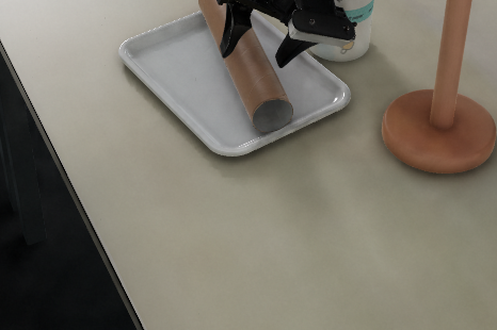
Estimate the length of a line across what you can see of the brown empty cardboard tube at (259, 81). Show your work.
Physical size: about 5.0 cm
Edges: (238, 92), (276, 73)
Size in the image = sqrt((276 - 238)^2 + (92 - 73)^2) = 42 px
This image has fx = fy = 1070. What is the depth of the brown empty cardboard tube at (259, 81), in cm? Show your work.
Distance = focal length * physical size / size in the image = 1070 * 5.0 / 42 = 127.4 cm
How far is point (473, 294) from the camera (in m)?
1.046
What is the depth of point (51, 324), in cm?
195.4
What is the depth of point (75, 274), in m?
2.049
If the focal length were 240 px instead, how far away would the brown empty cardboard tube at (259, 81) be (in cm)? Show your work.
Distance = focal length * physical size / size in the image = 240 * 5.0 / 42 = 28.6 cm
